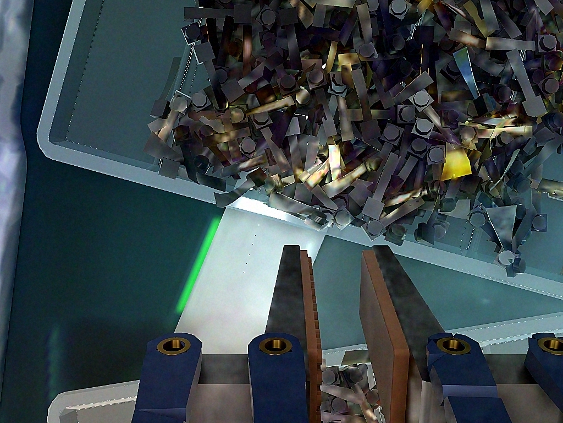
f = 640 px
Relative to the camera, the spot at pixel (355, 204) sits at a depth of 10.8 inches.
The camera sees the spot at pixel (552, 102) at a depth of 10.4 inches.
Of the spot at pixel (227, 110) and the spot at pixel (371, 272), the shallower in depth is the spot at pixel (371, 272).
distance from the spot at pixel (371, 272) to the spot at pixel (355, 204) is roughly 4.6 inches
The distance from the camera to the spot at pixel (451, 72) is 10.3 inches.
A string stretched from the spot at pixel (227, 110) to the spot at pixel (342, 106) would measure 2.0 inches.
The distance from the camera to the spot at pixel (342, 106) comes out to 10.3 inches.
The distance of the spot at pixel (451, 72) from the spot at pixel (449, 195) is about 2.0 inches.
